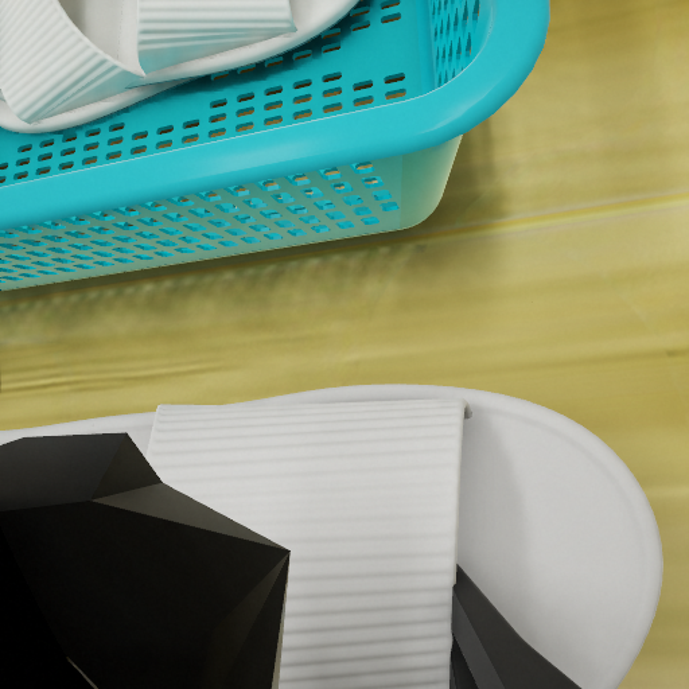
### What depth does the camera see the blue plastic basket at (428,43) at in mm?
257mm from the camera.

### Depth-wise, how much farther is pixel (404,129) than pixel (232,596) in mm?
116mm farther.

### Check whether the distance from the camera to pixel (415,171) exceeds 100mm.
Yes

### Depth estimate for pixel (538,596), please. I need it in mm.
That's 140mm.

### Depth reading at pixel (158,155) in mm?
That's 153mm.

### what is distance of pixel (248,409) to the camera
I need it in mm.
It's roughly 144mm from the lens.

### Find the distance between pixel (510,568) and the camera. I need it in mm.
I'd estimate 142mm.

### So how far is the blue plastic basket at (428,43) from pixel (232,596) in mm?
The distance is about 282mm.

